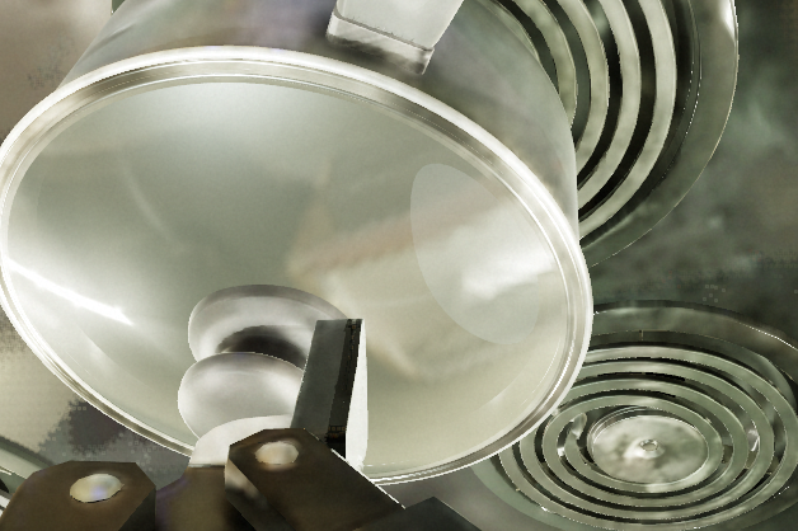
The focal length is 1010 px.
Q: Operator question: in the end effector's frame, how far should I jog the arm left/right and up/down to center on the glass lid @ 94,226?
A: Left: 5.1 in, down: 0.8 in.
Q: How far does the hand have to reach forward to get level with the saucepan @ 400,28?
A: 4.6 in.
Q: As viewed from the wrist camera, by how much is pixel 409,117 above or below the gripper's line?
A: Up: 0.6 in.
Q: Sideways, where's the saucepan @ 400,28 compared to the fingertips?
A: Left: 1.5 in.
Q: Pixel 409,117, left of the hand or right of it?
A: Left.
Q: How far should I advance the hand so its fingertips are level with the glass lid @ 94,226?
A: 5.1 in.
